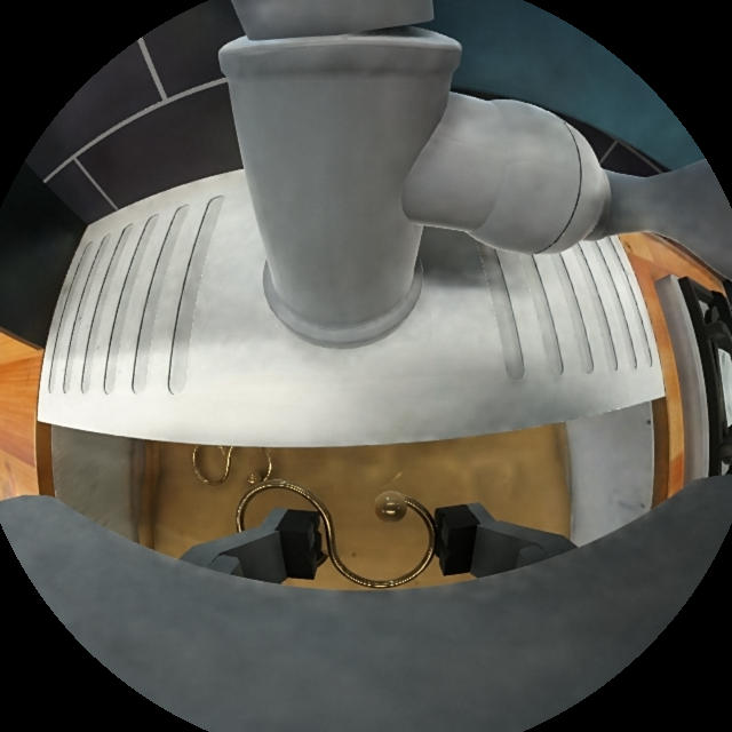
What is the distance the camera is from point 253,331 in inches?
3.12

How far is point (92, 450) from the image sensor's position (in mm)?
104

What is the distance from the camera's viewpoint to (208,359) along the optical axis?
77mm

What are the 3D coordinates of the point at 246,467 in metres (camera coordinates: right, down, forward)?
(-0.086, 0.073, 0.176)

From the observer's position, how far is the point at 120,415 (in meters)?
0.070

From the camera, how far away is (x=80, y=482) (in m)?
0.088

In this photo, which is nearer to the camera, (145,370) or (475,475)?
(145,370)

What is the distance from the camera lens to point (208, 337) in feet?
0.256

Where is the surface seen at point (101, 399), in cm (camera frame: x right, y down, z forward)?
(-10.3, 1.3, 7.1)

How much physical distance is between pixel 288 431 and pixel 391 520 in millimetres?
41

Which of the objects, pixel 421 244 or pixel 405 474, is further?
pixel 405 474

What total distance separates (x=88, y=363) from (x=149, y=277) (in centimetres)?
4.7

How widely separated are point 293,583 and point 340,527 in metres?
0.052

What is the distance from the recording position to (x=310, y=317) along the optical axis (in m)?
0.069

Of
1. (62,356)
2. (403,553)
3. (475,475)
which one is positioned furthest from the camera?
(475,475)

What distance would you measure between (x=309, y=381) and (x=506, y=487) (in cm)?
16.6

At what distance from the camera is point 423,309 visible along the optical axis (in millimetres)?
83
